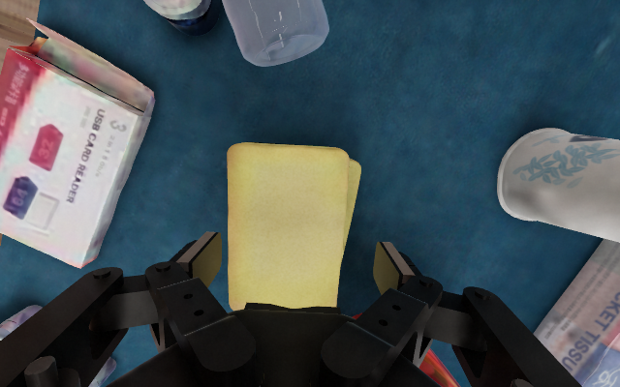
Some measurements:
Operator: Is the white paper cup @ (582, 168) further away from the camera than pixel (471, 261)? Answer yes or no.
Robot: no
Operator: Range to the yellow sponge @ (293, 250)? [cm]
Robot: 17
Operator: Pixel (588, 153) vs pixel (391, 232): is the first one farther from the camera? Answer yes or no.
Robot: no
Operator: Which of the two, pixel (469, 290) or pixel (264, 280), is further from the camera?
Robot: pixel (264, 280)
